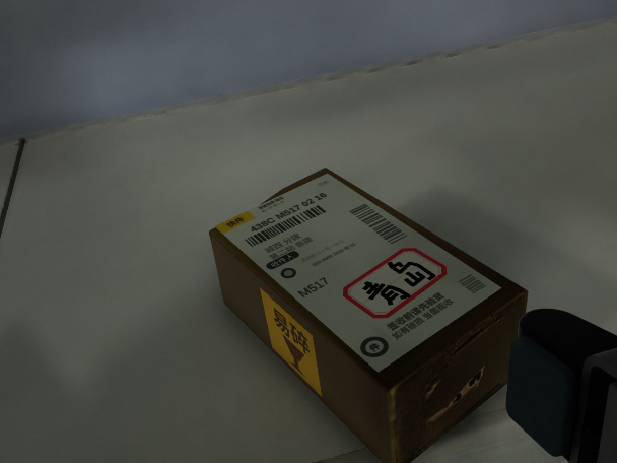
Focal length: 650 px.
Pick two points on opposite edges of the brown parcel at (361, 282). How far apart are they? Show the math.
Real size ≈ 15.0 cm
Edge pixels: (274, 194), (481, 404)
Size in pixels = √((481 - 274)² + (404 - 194)²) = 295 px
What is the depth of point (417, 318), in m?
0.276
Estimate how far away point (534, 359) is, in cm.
14.1
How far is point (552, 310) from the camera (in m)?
0.155
